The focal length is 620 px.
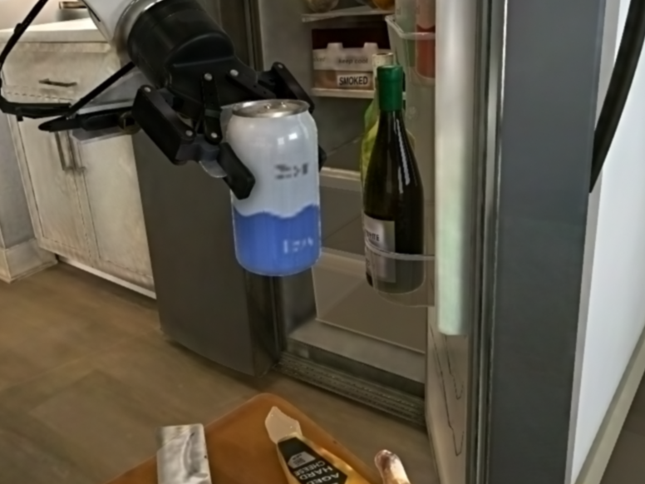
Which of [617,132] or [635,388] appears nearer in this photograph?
[617,132]

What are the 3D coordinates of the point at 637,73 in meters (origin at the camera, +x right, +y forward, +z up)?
(0.495, 1.011, 0.269)

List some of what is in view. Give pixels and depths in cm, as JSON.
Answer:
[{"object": "refrigerator door", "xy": [509, 287], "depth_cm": 73.7}, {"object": "white blue container", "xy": [277, 150], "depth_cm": 41.0}, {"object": "pale pack", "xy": [182, 456], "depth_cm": 56.3}, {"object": "dark wine bottle", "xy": [391, 170], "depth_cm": 78.1}]

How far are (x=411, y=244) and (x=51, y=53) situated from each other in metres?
1.532

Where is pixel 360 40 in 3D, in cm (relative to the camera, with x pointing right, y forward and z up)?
(8.7, 142.1, 47.3)

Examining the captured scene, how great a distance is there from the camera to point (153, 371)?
1757 mm

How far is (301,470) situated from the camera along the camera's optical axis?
57.4 cm

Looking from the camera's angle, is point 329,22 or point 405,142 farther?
point 329,22

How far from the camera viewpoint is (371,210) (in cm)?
80.8

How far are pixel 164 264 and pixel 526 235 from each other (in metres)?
1.205

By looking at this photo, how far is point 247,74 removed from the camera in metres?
0.482

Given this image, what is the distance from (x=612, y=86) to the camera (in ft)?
2.245

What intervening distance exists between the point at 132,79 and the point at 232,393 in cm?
128.0

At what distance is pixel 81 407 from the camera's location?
1616mm

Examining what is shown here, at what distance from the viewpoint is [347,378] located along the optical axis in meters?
1.588

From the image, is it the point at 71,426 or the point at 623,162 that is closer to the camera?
the point at 623,162

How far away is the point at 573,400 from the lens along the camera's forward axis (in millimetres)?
1110

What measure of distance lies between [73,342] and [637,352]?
1.561 metres
